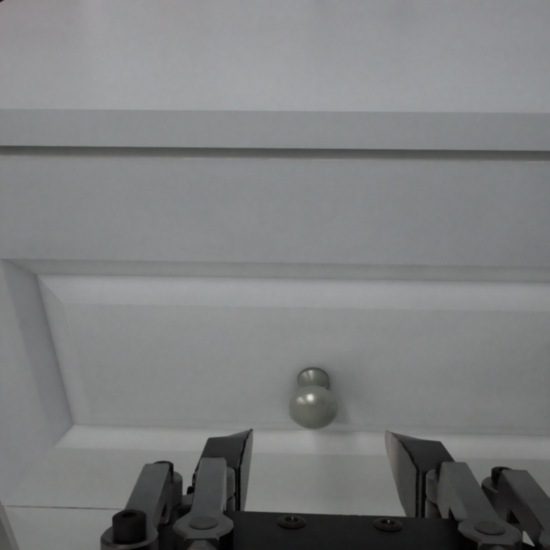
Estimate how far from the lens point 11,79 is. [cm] 27.4 centimetres
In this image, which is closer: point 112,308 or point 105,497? point 112,308
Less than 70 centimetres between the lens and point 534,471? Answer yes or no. yes
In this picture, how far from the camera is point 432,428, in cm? 33.8 centimetres
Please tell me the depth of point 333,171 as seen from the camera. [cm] 25.7 centimetres
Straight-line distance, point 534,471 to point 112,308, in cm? 23.8 centimetres
